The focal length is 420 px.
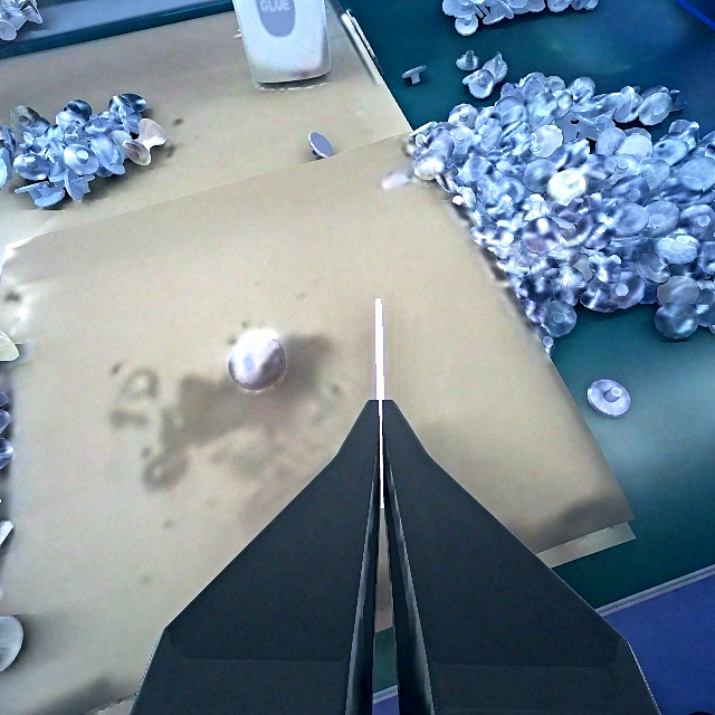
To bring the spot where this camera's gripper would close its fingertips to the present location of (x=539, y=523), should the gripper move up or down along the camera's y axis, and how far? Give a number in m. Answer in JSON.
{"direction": "down", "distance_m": 0.032}

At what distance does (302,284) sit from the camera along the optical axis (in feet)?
0.530

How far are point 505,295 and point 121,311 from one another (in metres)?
0.147

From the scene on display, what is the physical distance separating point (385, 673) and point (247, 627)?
0.329 ft

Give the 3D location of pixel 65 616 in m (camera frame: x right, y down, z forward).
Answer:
(-0.081, 0.072, 0.116)

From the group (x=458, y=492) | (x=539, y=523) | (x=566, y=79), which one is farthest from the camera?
(x=566, y=79)

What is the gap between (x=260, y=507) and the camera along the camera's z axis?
0.412 ft

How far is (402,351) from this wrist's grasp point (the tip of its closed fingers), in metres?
0.038

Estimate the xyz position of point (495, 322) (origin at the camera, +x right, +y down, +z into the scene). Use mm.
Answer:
(49, -13, 150)

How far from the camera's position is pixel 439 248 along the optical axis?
0.167m

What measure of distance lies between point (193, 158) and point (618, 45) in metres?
0.256

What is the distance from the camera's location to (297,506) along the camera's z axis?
0.202ft

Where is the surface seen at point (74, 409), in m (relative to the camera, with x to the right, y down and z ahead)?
(-0.097, 0.018, 0.144)

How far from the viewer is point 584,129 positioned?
20.1 centimetres

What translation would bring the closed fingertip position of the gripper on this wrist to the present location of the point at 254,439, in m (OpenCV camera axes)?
(-0.039, 0.010, 0.021)

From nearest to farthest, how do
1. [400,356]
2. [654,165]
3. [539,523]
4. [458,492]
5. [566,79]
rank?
[458,492] < [539,523] < [400,356] < [654,165] < [566,79]

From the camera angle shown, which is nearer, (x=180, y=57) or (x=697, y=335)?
(x=697, y=335)

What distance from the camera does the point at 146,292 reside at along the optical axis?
16.6cm

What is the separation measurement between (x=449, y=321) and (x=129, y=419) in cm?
11.5

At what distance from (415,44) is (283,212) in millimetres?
168

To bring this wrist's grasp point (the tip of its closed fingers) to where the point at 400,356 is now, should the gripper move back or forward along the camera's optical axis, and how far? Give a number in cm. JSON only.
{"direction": "forward", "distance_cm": 3.1}

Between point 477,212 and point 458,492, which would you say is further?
point 477,212

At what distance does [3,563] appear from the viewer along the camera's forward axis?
12.3cm

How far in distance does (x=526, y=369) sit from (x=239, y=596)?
121 mm

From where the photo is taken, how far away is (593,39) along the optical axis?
253mm

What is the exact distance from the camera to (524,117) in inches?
7.60
